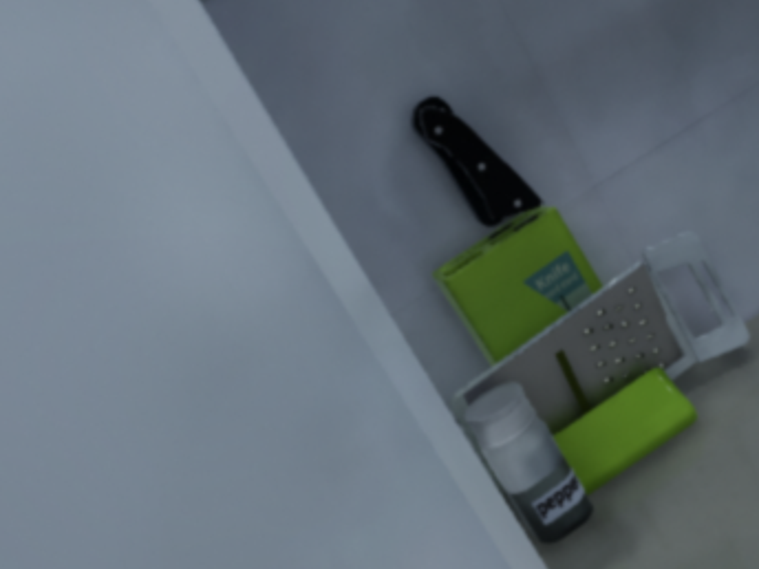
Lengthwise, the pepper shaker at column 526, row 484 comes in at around 5.1 inches.
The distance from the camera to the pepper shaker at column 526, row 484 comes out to 27.1 inches.
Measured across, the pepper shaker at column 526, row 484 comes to 2.1 inches.
